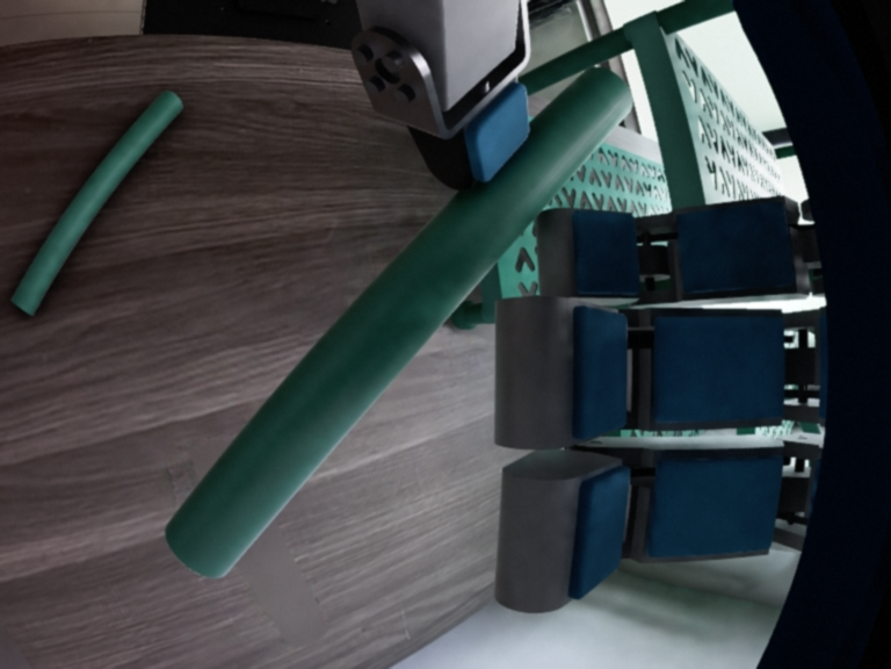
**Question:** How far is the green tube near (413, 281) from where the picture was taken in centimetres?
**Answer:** Roughly 10.3 cm.

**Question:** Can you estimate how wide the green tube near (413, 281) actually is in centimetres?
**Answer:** Roughly 1.9 cm.

